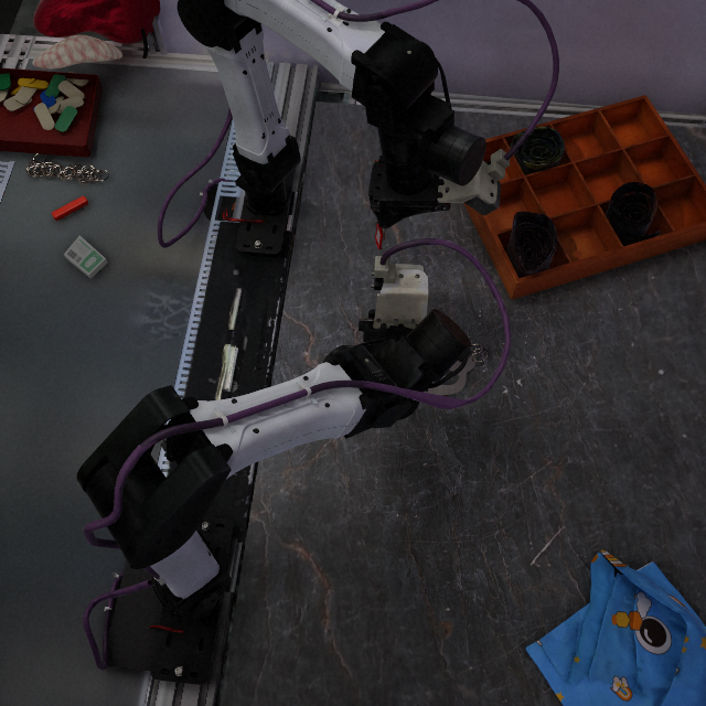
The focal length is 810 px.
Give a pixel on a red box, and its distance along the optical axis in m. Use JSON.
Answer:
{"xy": [76, 134], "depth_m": 1.350}

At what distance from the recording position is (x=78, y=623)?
3.323 feet

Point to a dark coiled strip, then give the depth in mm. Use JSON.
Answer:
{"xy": [536, 255], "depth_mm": 1201}

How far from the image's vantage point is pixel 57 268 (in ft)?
4.085

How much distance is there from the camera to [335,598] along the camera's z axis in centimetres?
102.5

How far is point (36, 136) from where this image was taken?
1.349 meters

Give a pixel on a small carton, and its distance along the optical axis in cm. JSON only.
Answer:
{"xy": [83, 254], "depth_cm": 124.2}

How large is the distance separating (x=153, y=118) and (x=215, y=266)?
322 mm

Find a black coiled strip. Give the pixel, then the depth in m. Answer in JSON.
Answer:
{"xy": [624, 203], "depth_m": 1.232}

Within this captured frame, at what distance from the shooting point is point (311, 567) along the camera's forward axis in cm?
104.3

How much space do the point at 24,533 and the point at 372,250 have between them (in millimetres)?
635

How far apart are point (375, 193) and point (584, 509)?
19.43 inches

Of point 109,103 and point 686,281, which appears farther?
point 109,103

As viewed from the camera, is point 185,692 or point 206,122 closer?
point 185,692

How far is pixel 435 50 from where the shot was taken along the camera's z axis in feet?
4.516

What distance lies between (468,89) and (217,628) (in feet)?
3.261

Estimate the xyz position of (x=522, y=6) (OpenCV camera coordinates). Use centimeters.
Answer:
(26.6, -54.4, 127.7)

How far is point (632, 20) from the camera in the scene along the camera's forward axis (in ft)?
4.184

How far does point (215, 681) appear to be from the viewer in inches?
38.76

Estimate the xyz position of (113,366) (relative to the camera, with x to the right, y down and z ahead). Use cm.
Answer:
(-34.5, 2.0, 117.0)

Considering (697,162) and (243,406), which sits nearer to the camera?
(243,406)
